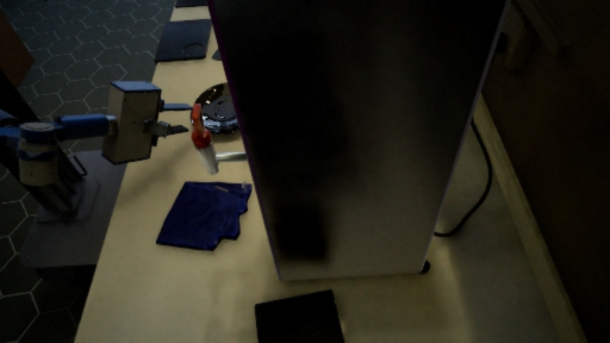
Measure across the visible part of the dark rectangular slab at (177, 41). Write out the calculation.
Physical size ≈ 15.0 cm
Edge pixels: (158, 43), (209, 39)
Size in the image = sqrt((209 - 158)^2 + (43 - 39)^2) = 51 px
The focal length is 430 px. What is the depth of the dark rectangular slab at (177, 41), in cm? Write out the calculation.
Depth = focal length * physical size / size in the image = 430 * 15.0 / 51 = 126.5 cm
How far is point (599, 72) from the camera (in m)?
0.572
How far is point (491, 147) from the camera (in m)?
0.911
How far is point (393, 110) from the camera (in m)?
0.456
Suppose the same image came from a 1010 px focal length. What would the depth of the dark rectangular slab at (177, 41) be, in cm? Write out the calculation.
Depth = focal length * physical size / size in the image = 1010 * 15.0 / 51 = 297.1 cm
